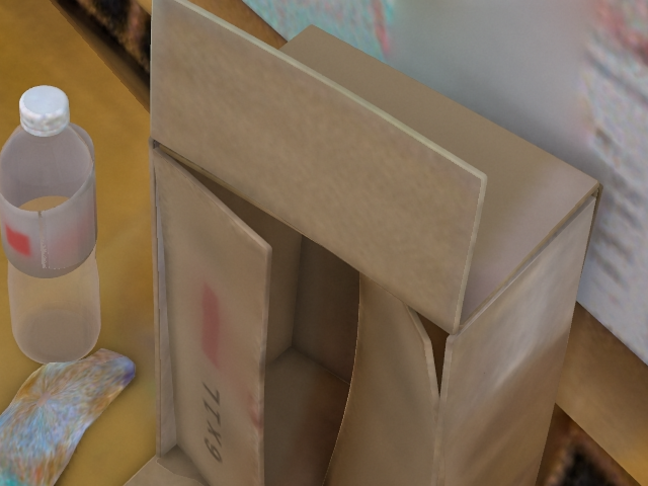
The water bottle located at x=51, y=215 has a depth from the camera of 1.1 metres.
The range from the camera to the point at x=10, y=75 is 1.5 metres.
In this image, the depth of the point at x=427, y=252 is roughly 0.9 metres.
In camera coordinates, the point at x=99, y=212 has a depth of 1.4 metres.
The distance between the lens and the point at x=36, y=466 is 1.2 metres.
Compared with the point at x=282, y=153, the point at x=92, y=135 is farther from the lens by 0.5 metres.
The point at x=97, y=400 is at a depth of 1.2 metres.
